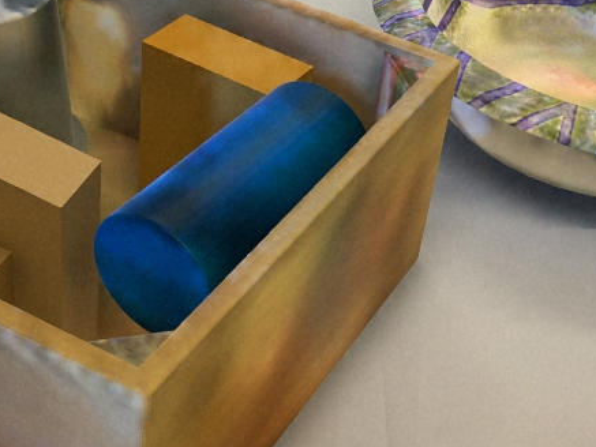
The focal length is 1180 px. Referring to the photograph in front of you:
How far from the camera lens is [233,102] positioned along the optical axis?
281 millimetres

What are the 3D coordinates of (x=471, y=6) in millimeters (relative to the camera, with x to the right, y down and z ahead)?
(60, -75, 404)

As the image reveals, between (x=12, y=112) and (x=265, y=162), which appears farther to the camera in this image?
(x=12, y=112)

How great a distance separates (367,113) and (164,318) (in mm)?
88

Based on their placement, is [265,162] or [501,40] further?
[501,40]

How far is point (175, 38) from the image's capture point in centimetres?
28.9

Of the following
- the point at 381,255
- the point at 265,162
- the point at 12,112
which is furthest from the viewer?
the point at 381,255

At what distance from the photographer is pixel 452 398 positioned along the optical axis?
279 mm

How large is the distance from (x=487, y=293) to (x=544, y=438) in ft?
0.161

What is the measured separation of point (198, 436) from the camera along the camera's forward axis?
0.216m

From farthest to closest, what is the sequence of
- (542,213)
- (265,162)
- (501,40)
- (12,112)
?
(501,40)
(542,213)
(12,112)
(265,162)

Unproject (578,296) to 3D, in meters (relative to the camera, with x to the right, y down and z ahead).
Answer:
(0.075, 0.019, 0.313)

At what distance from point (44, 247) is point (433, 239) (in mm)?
123

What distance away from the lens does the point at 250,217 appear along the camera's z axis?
0.758 ft

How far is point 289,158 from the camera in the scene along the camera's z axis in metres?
0.243

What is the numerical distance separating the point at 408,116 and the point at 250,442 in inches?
3.06

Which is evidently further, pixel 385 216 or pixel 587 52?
pixel 587 52

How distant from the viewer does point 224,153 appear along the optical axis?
239 mm

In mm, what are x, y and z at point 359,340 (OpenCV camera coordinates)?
(15, 29, 292)

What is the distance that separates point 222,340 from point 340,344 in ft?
0.248

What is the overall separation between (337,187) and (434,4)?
0.168 metres

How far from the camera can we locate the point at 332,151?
0.822ft

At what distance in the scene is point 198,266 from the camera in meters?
0.220
